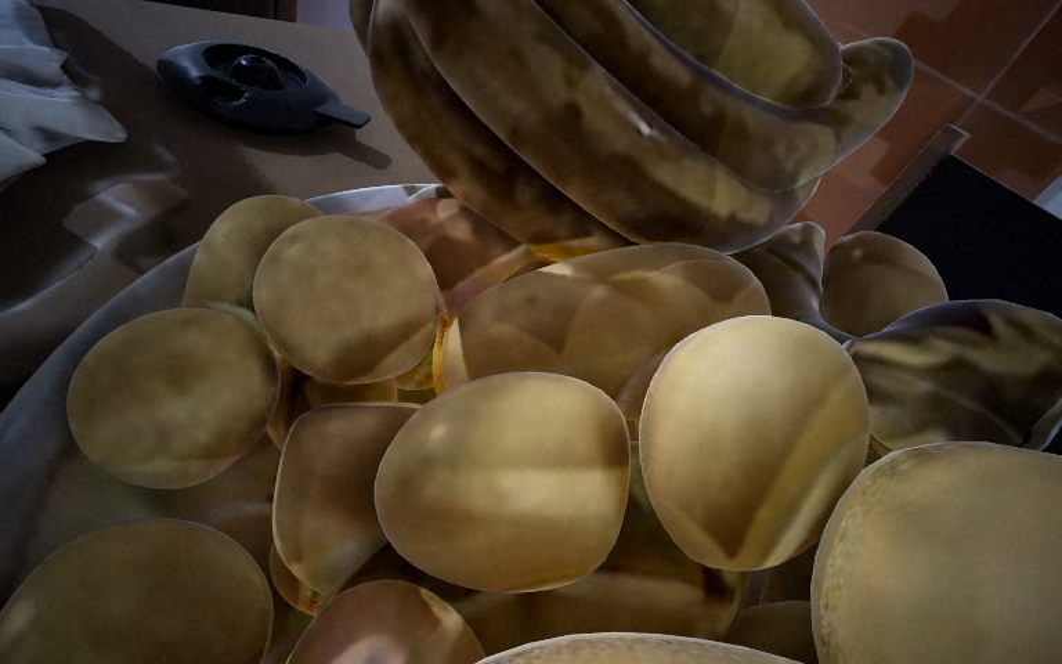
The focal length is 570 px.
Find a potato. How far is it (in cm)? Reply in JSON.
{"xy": [327, 292], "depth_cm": 11.5}
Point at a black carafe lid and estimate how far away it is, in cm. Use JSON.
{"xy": [264, 83], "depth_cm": 28.9}
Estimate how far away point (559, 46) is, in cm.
11.9
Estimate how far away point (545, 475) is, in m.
0.082
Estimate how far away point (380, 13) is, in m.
0.144
